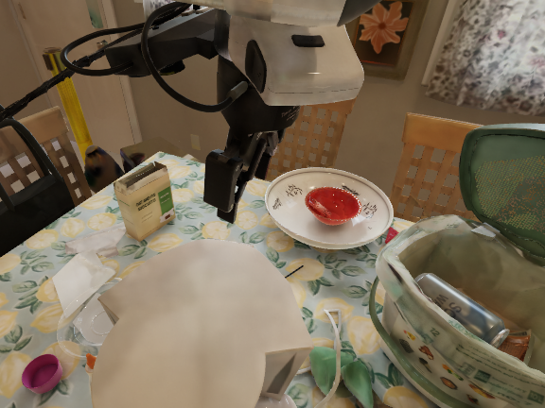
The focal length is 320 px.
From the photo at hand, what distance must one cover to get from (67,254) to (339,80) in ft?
2.67

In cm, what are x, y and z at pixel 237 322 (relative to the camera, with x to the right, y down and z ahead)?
(-3.4, 11.4, 30.4)

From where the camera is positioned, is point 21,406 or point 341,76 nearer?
point 341,76

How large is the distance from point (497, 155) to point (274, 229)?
515 millimetres

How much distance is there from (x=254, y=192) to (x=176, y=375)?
0.77m

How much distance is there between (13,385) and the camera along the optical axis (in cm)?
51.8

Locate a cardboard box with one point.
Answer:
(143, 204)

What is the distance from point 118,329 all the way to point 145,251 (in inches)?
20.42

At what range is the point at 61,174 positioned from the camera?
1.04 metres

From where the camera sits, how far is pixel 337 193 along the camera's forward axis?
0.94 m

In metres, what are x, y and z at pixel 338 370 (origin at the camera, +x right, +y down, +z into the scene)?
(0.101, 0.261, 0.511)

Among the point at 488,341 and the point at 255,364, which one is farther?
the point at 488,341

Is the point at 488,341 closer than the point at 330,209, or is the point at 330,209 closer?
the point at 488,341

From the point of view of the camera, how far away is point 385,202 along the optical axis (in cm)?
88.5

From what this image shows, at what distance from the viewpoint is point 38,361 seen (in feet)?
1.75

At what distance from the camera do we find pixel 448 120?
1.02 meters

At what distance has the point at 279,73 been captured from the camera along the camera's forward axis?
18.3 centimetres

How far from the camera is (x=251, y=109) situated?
256mm
